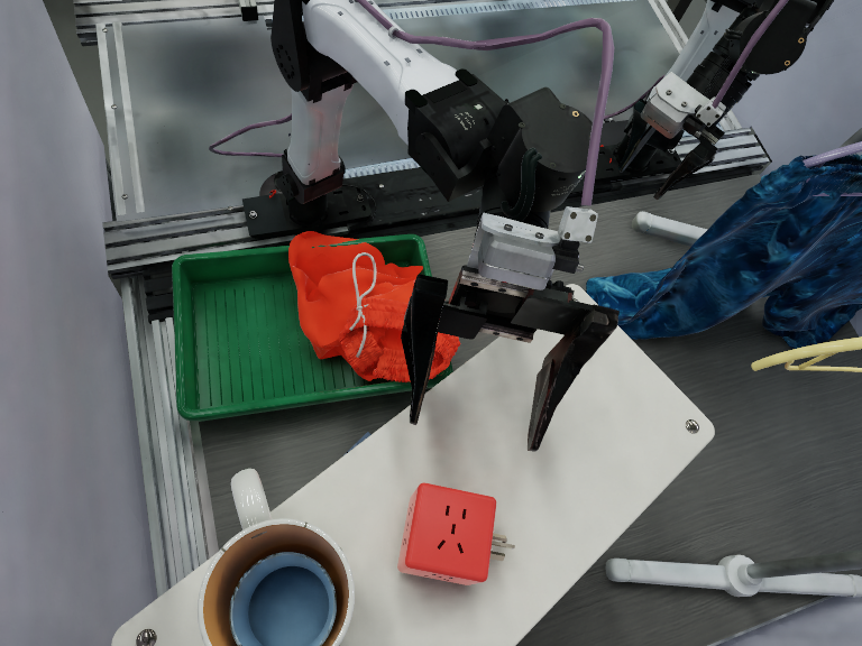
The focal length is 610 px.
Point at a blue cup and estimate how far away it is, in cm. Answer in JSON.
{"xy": [296, 583], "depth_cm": 45.9}
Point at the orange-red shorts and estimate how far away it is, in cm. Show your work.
Pixel: (339, 285)
Edges: (344, 358), (357, 244)
Size in pixels = √((357 − 344)² + (358 − 244)²) = 115 px
True size ≈ 17.9 cm
Depth = focal length × true size ÷ size in pixels = 610 × 17.9 ÷ 115 = 94.9 cm
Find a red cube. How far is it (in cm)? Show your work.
Pixel: (445, 544)
Edges: (405, 526), (515, 547)
Size in pixels = √((515 − 405)² + (547 − 526)²) = 112 px
True size ≈ 8.5 cm
Depth = focal length × true size ÷ size in pixels = 610 × 8.5 ÷ 112 = 46.3 cm
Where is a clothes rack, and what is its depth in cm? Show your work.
Pixel: (730, 577)
Edges: (733, 555), (733, 595)
Size in pixels = 595 − 555 = 40 px
True size ≈ 5.3 cm
Depth = focal length × true size ÷ size in pixels = 610 × 5.3 ÷ 40 = 80.8 cm
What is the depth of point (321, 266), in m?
0.939
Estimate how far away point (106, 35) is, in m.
1.120
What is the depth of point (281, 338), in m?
0.922
